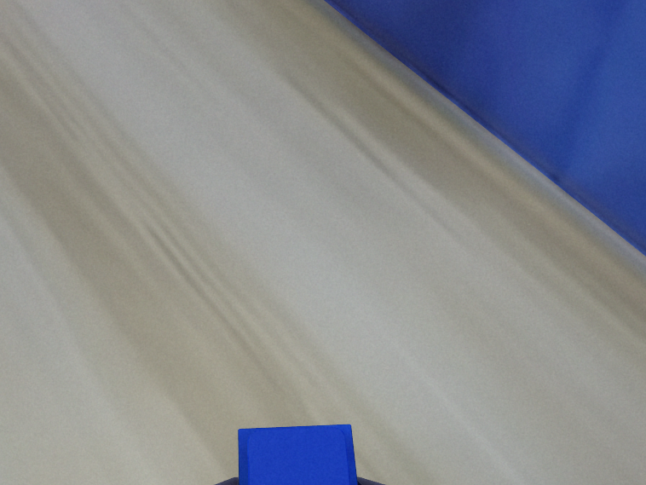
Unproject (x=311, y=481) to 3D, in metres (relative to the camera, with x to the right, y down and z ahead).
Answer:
(-0.003, 0.062, 0.199)

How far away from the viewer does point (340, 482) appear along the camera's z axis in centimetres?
20.0

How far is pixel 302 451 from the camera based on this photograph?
8.02 inches

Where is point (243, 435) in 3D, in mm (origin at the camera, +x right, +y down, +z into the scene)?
(-22, 53, 210)

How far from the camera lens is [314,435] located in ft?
0.678

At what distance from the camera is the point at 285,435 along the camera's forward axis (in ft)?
0.675

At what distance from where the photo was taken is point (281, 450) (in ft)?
0.667

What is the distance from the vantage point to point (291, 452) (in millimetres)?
203

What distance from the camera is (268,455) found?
20.2 centimetres

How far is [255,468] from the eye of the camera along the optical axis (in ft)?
0.657

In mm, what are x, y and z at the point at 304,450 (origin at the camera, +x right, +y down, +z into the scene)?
(-5, 55, 204)

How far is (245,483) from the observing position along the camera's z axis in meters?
0.202
